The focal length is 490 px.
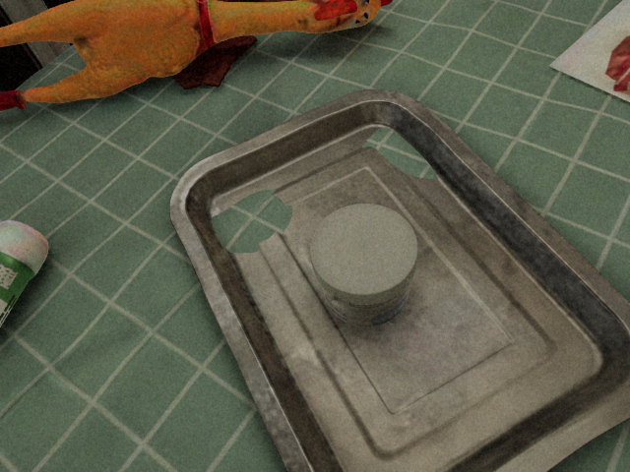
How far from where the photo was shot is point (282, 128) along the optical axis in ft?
1.119

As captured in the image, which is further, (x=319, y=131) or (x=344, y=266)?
(x=319, y=131)

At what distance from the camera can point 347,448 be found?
23.7cm

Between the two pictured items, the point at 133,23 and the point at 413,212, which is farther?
the point at 133,23

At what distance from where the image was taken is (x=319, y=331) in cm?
27.2

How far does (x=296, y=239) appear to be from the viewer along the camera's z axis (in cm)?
30.8

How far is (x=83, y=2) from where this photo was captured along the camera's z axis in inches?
14.09

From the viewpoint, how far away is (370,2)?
38.3 centimetres

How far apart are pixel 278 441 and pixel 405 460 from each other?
60 mm

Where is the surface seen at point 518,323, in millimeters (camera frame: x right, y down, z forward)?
(108, 46, 261)

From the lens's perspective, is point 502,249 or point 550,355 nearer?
point 550,355

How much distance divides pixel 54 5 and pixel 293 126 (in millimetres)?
481

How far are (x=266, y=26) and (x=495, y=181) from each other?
21.8cm

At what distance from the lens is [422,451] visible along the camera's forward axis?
0.233 m

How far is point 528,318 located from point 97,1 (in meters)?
0.357

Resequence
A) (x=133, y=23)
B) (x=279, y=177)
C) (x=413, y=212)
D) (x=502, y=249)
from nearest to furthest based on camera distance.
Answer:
(x=502, y=249) → (x=413, y=212) → (x=279, y=177) → (x=133, y=23)

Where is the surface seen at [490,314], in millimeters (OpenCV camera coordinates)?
(95, 42, 266)

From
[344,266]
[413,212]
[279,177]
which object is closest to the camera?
[344,266]

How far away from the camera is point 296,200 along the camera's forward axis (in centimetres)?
32.4

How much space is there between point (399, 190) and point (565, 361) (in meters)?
0.137

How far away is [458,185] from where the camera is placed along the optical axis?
311mm

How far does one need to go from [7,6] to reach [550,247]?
0.580 metres

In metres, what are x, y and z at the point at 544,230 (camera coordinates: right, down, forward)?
(0.128, -0.003, 0.274)
